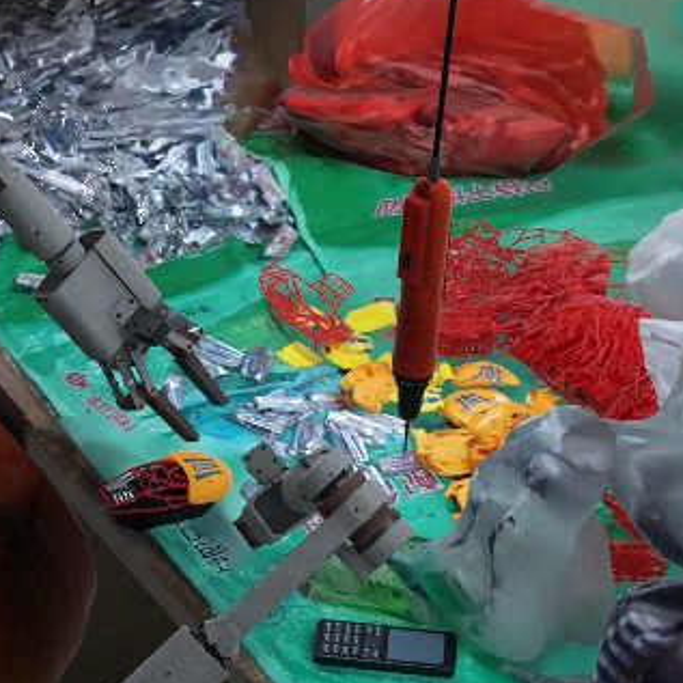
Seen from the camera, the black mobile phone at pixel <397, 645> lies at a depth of 3.0 metres.
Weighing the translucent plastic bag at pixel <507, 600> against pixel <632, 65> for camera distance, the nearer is the translucent plastic bag at pixel <507, 600>.
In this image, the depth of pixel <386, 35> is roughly 3.5 metres.
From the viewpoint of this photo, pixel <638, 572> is 3.1 metres away.
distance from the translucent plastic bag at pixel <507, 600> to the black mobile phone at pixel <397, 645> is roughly 0.1 metres
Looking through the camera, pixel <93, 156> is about 3.5 metres away.
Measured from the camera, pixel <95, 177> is 3.5 metres away.
